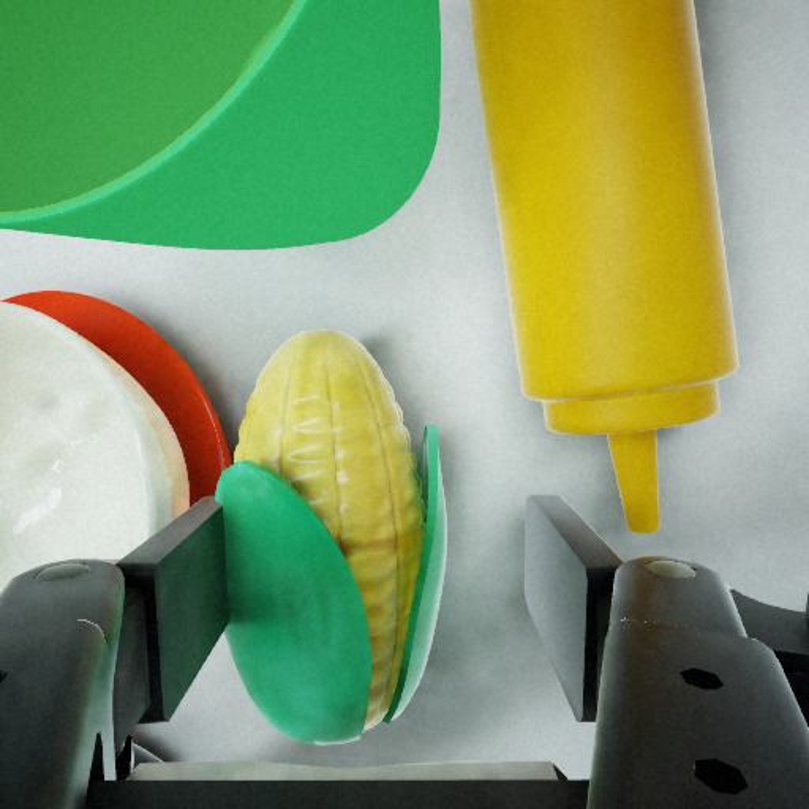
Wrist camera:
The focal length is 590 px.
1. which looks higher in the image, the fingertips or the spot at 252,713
The fingertips.
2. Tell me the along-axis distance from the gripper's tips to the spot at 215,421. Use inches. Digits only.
0.8
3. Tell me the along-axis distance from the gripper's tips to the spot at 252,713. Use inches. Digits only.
1.2
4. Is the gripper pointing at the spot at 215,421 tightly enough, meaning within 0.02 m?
Nope.
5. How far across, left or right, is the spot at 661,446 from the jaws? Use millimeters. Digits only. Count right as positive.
+56
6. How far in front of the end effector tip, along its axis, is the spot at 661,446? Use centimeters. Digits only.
0.7
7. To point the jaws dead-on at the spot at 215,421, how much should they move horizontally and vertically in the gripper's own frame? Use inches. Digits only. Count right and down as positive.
-1.5, -0.8
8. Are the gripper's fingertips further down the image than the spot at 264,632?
Nope.
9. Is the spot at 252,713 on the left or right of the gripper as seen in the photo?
left
